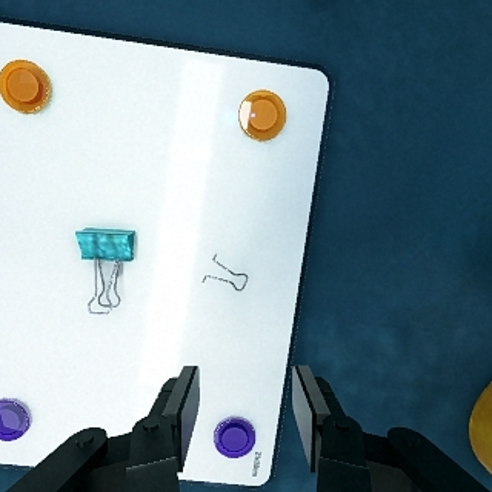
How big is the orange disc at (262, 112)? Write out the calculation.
Actual span ≈ 3.1 cm
Edge pixels: (262, 89), (262, 141)
Span in pixels = 141 − 89 = 52 px
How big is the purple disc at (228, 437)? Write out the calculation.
Actual span ≈ 2.9 cm
Edge pixels: (213, 437), (255, 437)
Span in pixels = 255 − 213 = 42 px
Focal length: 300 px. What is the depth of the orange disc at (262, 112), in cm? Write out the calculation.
Distance = focal length × actual span ÷ span in pixels = 300 × 3.1 ÷ 52 = 17.9 cm
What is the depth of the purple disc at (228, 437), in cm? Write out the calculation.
Distance = focal length × actual span ÷ span in pixels = 300 × 2.9 ÷ 42 = 20.7 cm
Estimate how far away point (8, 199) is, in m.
0.192
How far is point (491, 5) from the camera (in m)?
0.192
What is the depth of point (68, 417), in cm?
21.1
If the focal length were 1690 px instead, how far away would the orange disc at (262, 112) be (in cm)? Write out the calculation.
Distance = focal length × actual span ÷ span in pixels = 1690 × 3.1 ÷ 52 = 100.8 cm
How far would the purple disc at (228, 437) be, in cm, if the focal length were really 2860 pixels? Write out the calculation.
Distance = focal length × actual span ÷ span in pixels = 2860 × 2.9 ÷ 42 = 197.5 cm
